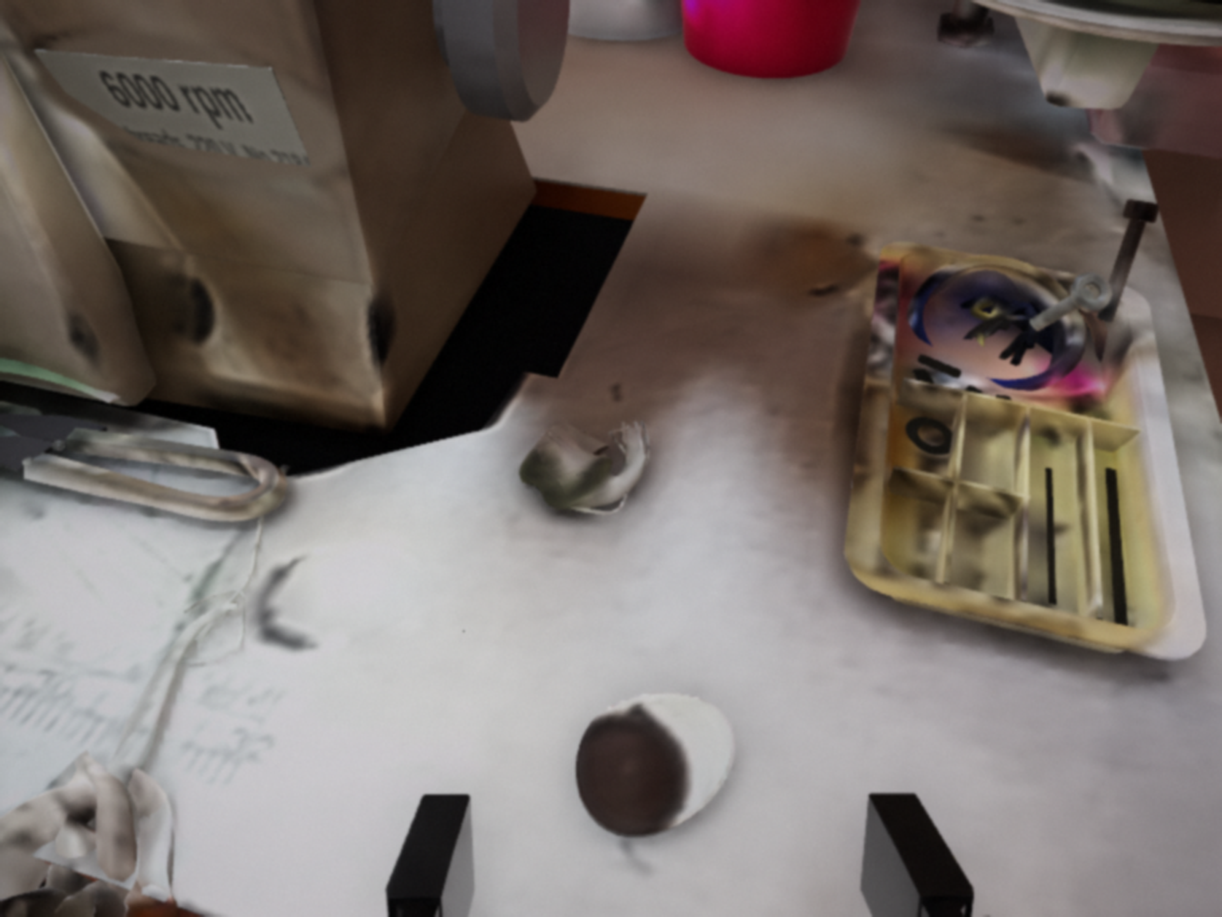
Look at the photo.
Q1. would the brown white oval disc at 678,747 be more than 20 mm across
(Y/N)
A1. Y

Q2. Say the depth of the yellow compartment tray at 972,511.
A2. 218 mm

